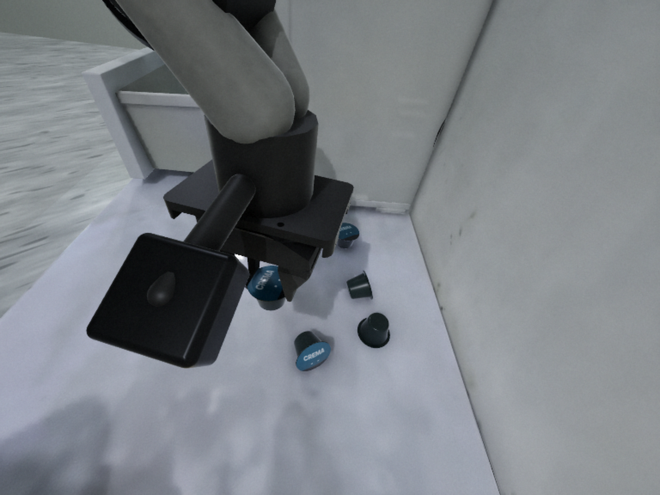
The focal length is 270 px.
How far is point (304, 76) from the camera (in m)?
0.137
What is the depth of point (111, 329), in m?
0.092
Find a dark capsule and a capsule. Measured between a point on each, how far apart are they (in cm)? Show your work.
Dark capsule: pixel (358, 282), depth ≈ 33.4 cm
Capsule: pixel (314, 347), depth ≈ 26.6 cm
Difference in the image plane ≈ 7.5 cm
Depth difference = 33.4 − 26.6 = 6.8 cm
Straight-line distance = √(difference in the image plane² + depth difference²) = √(7.5² + 6.8²) = 10.1 cm
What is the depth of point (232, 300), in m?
0.107
